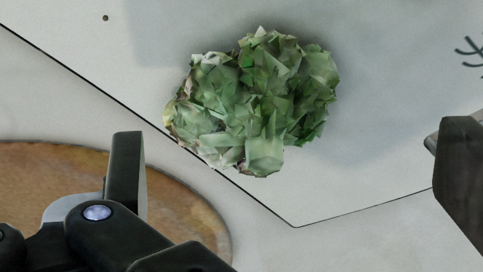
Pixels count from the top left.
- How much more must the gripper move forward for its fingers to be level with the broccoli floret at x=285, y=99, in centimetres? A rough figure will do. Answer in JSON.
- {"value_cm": 4}
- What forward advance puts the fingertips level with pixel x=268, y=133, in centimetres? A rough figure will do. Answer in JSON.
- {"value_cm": 4}
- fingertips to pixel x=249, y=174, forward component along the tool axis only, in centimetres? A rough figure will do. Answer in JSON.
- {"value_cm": 6}
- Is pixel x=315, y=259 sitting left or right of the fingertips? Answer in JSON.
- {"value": "right"}
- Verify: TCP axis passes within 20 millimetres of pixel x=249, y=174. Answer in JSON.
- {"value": false}
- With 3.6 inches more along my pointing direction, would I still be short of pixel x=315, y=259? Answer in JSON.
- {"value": true}
